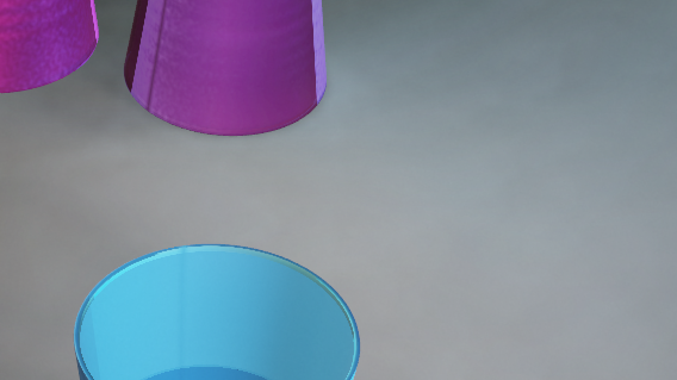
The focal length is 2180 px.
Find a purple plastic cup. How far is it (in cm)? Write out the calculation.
Position in the image: (206, 13)
Edge pixels: (133, 19), (323, 19)
Size in pixels = 323 - 133 = 190 px
Physical size ≈ 6.8 cm
Depth = focal length × physical size / size in pixels = 2180 × 6.8 / 190 = 78.0 cm
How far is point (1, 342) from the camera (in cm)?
68.3
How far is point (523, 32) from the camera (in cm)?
85.1
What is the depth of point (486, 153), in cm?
78.7
